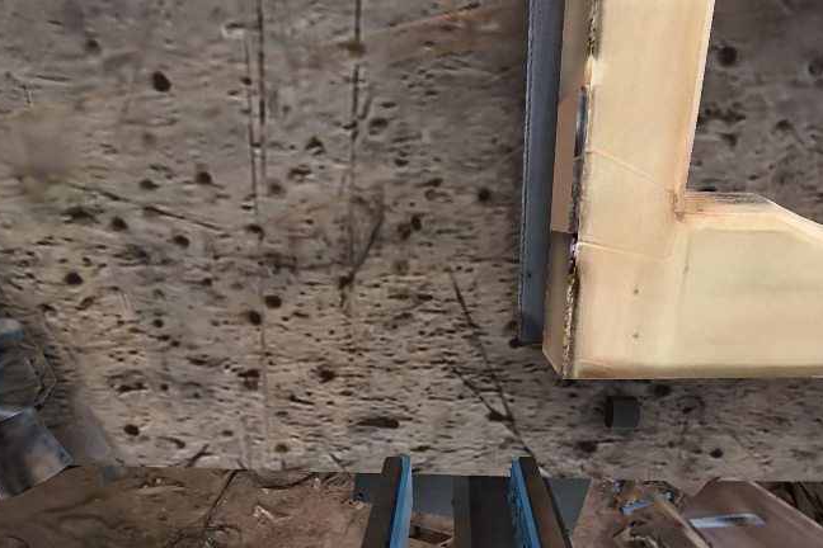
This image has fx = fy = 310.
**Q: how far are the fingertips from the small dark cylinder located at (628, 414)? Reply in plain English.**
That's about 126 mm.

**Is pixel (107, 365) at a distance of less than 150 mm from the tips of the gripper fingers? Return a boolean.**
False

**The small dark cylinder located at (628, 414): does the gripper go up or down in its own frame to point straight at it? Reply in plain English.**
You'd move down.

